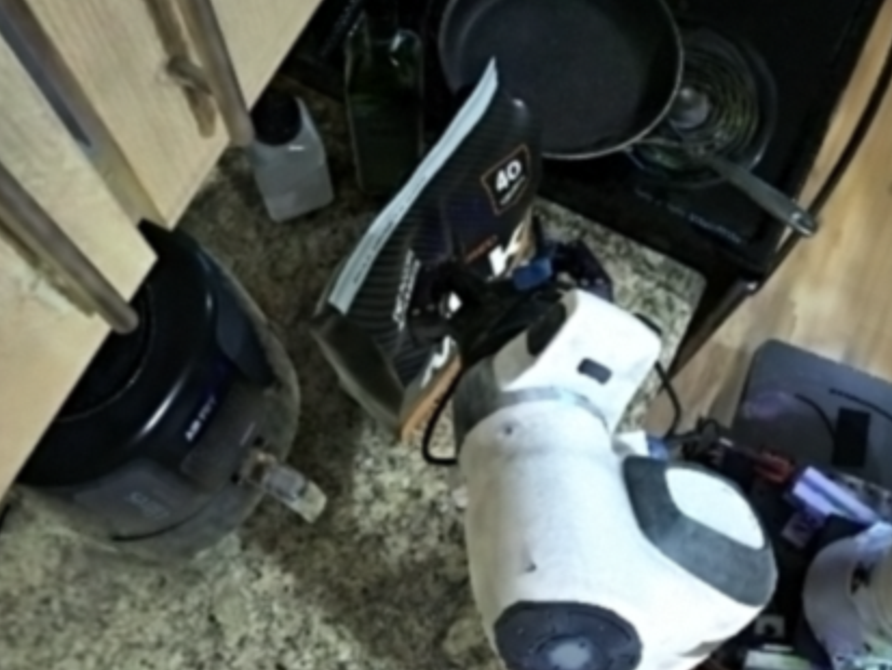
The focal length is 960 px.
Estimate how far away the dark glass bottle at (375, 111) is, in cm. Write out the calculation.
Actual size ≈ 7.3 cm
Edge pixels: (348, 111), (421, 111)
Size in pixels = 421 - 348 = 73 px
Depth = focal length · actual size / size in pixels = 960 · 7.3 / 73 = 96.0 cm
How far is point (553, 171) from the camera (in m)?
1.097
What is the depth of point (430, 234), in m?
0.869
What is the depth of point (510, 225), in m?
0.958
